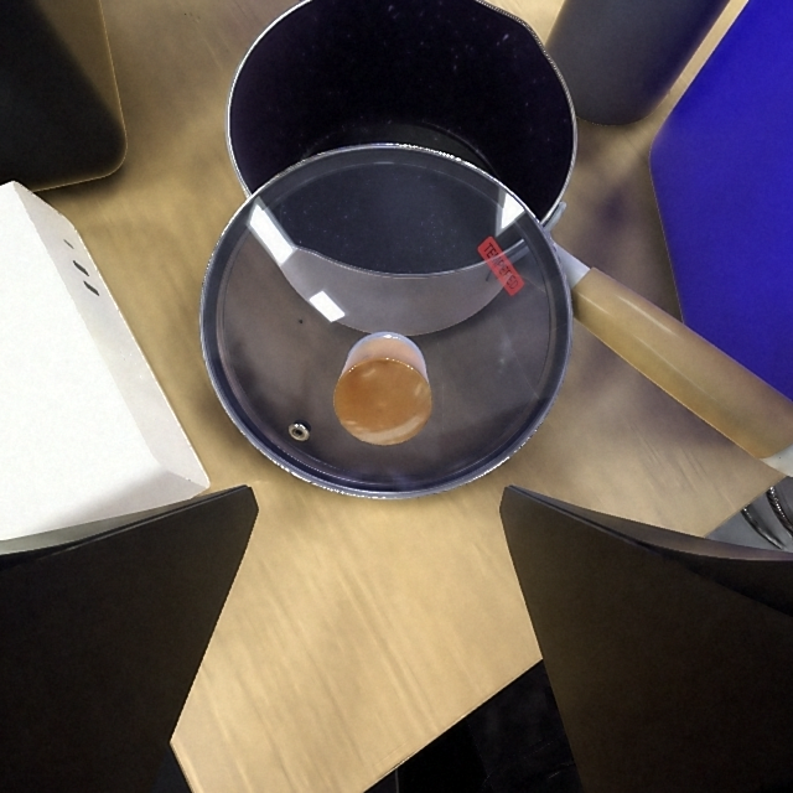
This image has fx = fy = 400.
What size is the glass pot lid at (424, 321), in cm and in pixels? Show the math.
Real size ≈ 16.9 cm
Endpoints: (198, 321), (573, 321)
Size in pixels = 573 - 198 = 375 px
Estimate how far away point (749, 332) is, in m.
0.205
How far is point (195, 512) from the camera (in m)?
0.085
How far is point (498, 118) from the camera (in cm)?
24.1
